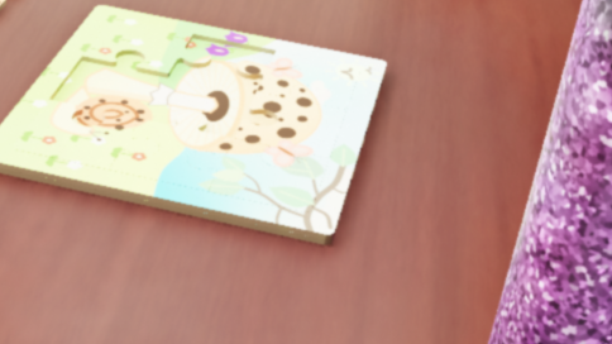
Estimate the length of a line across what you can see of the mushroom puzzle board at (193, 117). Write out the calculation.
Actual span ≈ 14.5 cm
Opposite edges: (35, 82), (360, 154)
Apparent span = sqrt((360 - 35)^2 + (154 - 82)^2) = 333 px
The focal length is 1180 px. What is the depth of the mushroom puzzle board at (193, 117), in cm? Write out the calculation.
Distance from the camera = focal length * actual span / apparent span = 1180 * 14.5 / 333 = 51.4 cm
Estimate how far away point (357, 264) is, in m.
0.44
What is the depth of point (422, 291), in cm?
43.0
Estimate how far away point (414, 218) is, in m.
0.47
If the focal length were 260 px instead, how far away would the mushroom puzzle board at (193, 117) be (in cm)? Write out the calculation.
Distance from the camera = focal length * actual span / apparent span = 260 * 14.5 / 333 = 11.3 cm
